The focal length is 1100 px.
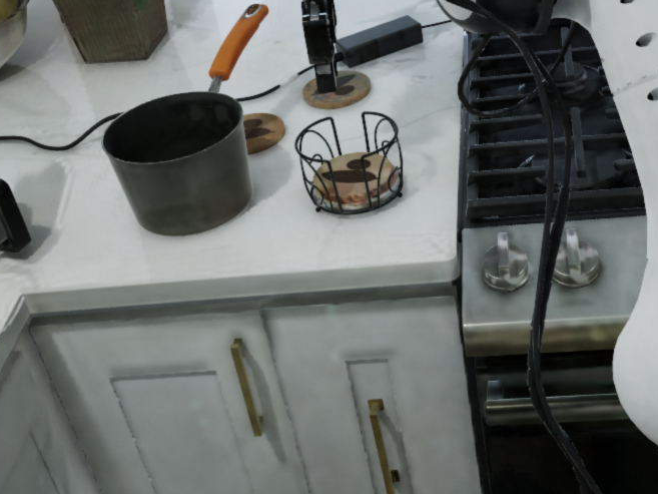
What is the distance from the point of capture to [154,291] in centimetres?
126.5

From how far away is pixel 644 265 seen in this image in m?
1.139

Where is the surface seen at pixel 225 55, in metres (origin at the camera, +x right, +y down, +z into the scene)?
(-0.130, -0.242, 1.409)

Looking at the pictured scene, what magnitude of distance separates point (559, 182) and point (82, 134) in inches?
26.62

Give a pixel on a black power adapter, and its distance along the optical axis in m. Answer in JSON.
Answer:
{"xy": [372, 45], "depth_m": 1.619}

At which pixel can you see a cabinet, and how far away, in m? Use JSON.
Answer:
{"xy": [386, 436], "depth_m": 1.397}

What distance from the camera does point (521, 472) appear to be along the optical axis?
131.1cm

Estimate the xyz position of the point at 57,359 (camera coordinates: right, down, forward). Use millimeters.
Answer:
(-334, 139, 1365)

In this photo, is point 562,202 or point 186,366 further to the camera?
point 186,366

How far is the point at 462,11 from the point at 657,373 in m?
0.285

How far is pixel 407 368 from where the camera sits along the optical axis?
1.320m

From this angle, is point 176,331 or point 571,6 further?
point 176,331

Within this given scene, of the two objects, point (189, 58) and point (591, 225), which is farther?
point (189, 58)

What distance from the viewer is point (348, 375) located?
1.337m

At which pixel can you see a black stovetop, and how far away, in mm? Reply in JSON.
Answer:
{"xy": [476, 129], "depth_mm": 1368}

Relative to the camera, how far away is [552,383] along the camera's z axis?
4.041ft

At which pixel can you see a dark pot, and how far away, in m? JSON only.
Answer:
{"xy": [163, 179], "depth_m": 1.272}

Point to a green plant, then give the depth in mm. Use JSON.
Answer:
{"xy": [110, 11], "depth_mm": 1720}

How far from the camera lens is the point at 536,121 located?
4.434 feet

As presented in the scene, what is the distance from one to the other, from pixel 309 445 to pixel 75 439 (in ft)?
1.022

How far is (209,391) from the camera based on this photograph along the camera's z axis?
54.18 inches

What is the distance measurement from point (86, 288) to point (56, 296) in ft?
0.128
